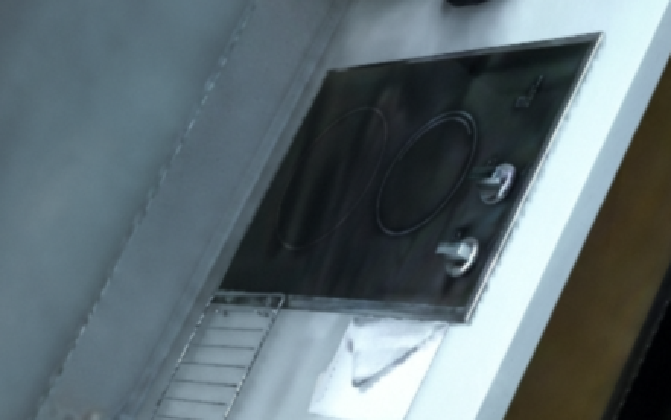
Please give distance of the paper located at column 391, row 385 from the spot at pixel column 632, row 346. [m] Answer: 0.2
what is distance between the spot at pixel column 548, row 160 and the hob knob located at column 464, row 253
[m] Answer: 0.1
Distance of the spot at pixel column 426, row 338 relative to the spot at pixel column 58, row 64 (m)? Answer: 0.6
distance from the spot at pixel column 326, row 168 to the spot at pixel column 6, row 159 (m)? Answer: 0.3
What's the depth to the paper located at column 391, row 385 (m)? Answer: 1.8
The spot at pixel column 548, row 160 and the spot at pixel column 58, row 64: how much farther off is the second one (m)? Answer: 0.4
